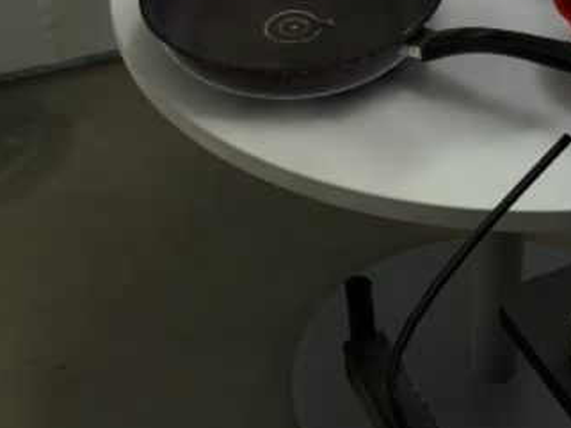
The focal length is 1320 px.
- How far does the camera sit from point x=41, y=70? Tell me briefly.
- Roughly 2.6 meters.
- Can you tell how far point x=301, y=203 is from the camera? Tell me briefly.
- Around 2.3 meters.
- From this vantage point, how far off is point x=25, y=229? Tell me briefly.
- 2.3 meters or so.
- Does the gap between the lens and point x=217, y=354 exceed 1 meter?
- Yes
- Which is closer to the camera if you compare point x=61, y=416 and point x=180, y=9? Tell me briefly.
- The closer one is point x=180, y=9.
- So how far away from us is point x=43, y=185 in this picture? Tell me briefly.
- Its depth is about 2.4 meters.
